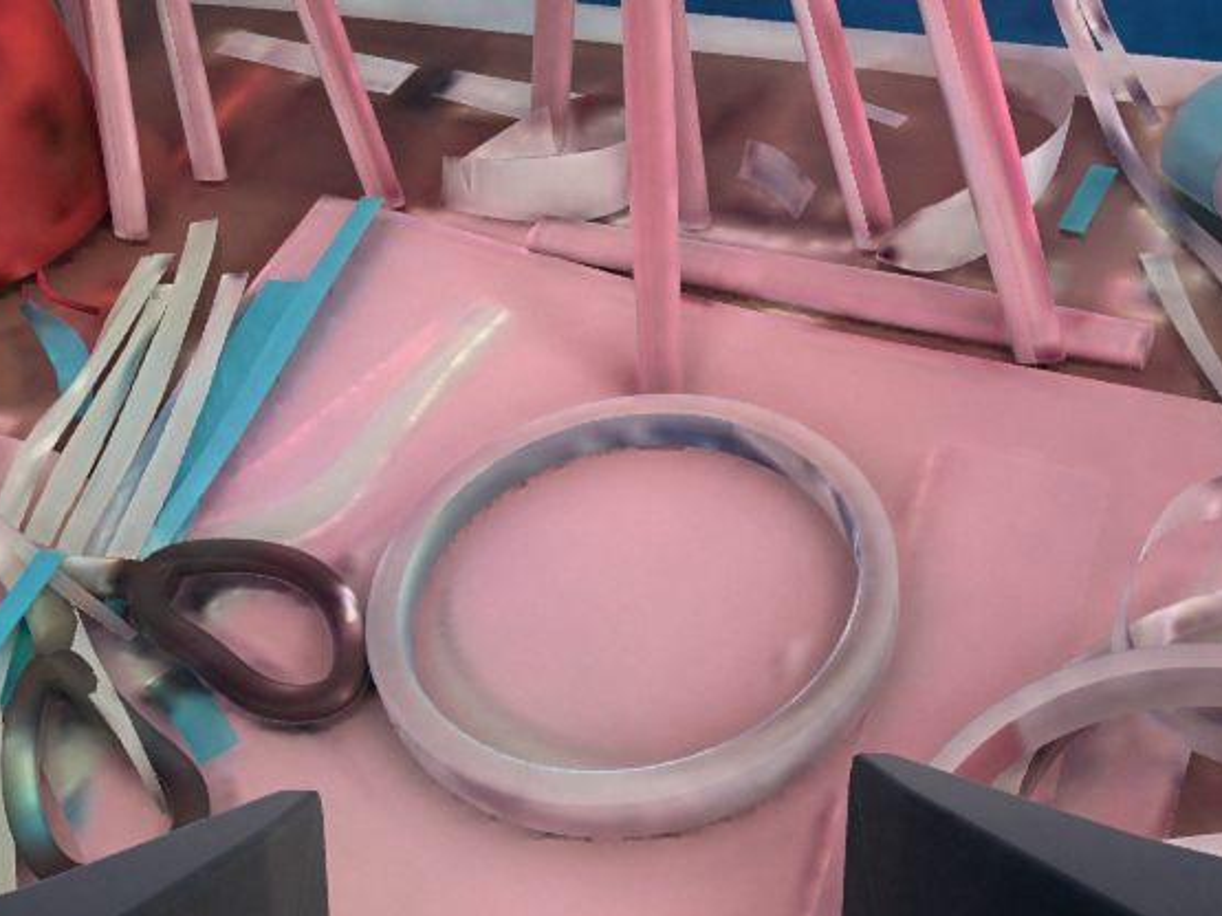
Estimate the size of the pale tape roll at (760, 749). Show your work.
True size ≈ 8.8 cm
Opposite edges: (365, 616), (897, 616)
Size in pixels = 897 − 365 = 532 px
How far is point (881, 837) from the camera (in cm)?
8.9
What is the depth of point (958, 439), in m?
0.289
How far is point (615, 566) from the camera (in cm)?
28.2
